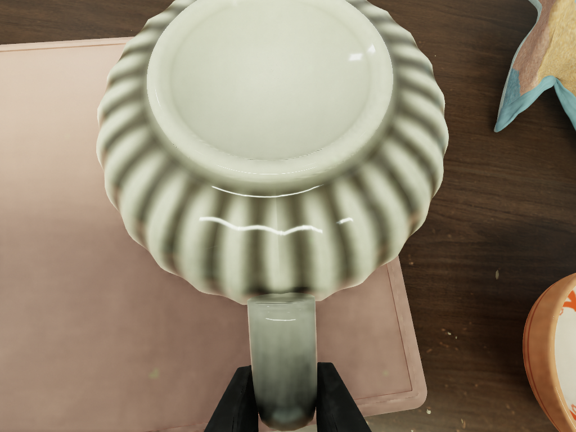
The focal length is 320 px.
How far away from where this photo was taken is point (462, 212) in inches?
9.44

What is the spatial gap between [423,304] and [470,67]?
0.674 feet

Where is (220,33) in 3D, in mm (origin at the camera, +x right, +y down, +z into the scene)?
(-17, -44, 79)

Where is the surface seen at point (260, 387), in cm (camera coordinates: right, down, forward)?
(-0.6, 3.9, 7.4)

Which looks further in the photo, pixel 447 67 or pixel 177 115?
pixel 447 67

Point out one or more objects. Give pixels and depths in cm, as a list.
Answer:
- grey striped mug [288, 138]: 6.9 cm

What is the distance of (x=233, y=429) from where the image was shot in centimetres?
6.7

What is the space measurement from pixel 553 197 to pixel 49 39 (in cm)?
41.9

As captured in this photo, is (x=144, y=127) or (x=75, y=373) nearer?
(x=144, y=127)

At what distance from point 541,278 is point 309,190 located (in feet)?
0.800

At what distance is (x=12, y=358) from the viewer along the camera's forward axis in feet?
0.408

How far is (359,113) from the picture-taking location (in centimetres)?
7.1

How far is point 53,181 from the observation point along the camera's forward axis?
14.4cm

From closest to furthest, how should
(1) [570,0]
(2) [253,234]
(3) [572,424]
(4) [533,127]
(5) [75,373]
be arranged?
(2) [253,234] → (5) [75,373] → (3) [572,424] → (1) [570,0] → (4) [533,127]

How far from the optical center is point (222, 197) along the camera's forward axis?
0.067 m

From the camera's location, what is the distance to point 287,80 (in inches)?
2.92

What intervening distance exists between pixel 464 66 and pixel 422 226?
152mm

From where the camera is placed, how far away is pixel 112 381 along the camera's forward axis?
12.4 centimetres
